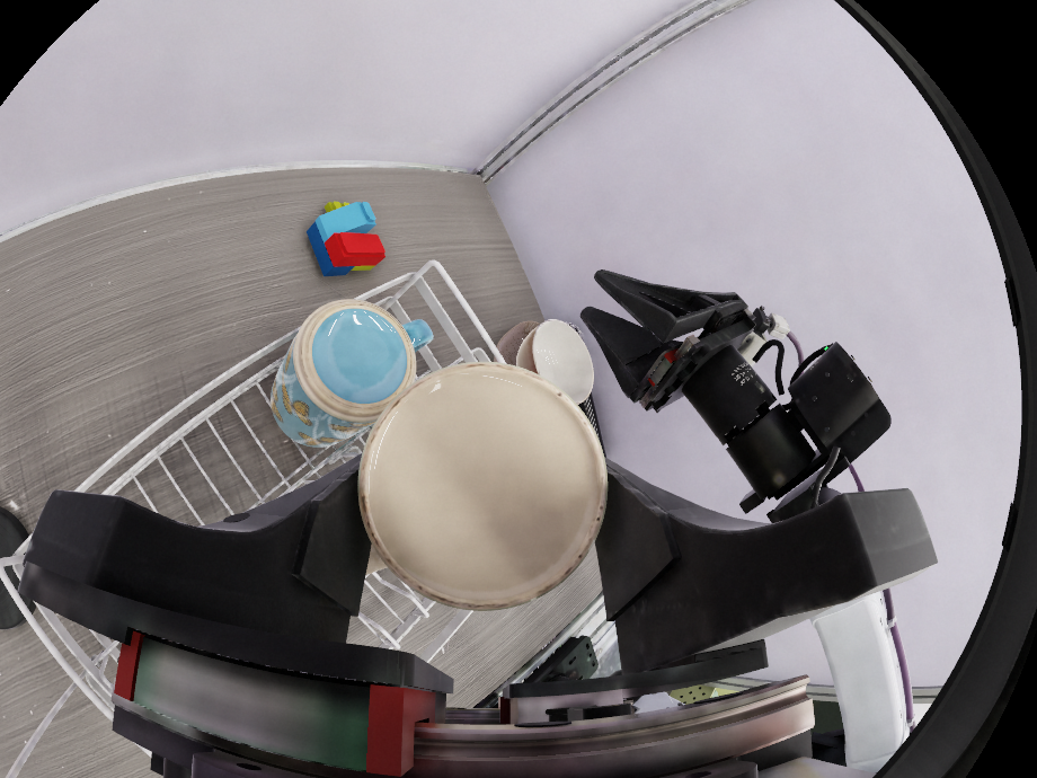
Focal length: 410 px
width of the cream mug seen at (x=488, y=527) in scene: 2.8 inches
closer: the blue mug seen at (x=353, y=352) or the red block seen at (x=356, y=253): the blue mug
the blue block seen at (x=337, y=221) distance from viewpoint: 14.4 inches
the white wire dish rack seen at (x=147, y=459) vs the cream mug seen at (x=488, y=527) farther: the white wire dish rack
